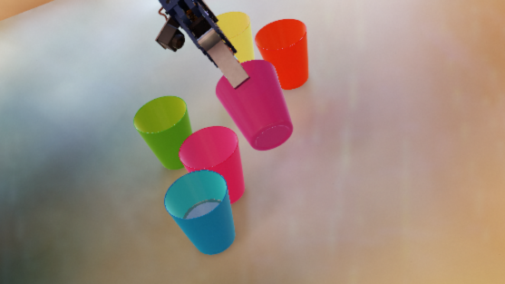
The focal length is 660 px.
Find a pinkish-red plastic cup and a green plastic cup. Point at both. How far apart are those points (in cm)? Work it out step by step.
Pinkish-red plastic cup: at (220, 159), depth ~ 87.8 cm
Green plastic cup: at (166, 136), depth ~ 87.8 cm
Gap across the image ~ 7.9 cm
Depth gap = 87.8 - 87.8 = 0.0 cm
Distance = sqrt(gap across the image**2 + depth gap**2) = sqrt(7.9**2 + 0.0**2) = 7.9 cm
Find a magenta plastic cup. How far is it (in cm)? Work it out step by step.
Location: (253, 98)
Edge pixels: (245, 81), (284, 142)
Size in pixels = sqrt((284 - 245)**2 + (142 - 81)**2) = 72 px
Physical size ~ 8.3 cm
Distance from the camera = focal length * physical size / size in pixels = 660 * 8.3 / 72 = 76.1 cm
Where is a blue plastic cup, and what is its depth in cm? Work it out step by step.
Location: (209, 230)
Edge pixels: (191, 171), (206, 253)
Size in pixels = sqrt((206 - 191)**2 + (253 - 171)**2) = 83 px
Physical size ~ 10.2 cm
Distance from the camera = focal length * physical size / size in pixels = 660 * 10.2 / 83 = 81.1 cm
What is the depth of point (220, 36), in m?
0.753
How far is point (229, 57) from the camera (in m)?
0.747
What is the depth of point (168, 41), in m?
0.781
